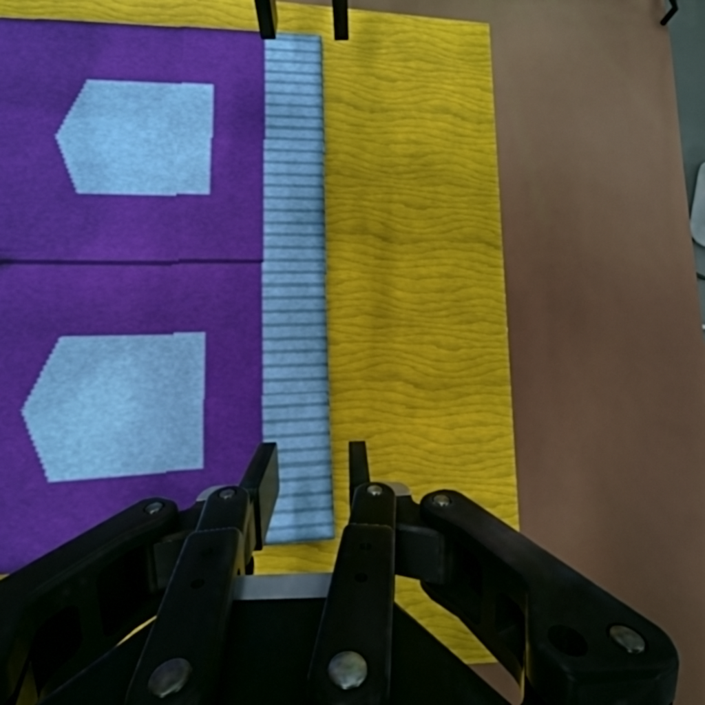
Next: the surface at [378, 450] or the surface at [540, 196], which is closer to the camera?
The surface at [378, 450]
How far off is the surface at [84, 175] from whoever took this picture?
8.1 inches
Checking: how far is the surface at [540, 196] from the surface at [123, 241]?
11.8 inches
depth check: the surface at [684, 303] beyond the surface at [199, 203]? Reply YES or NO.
YES
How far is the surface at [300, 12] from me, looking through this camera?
9.4 inches
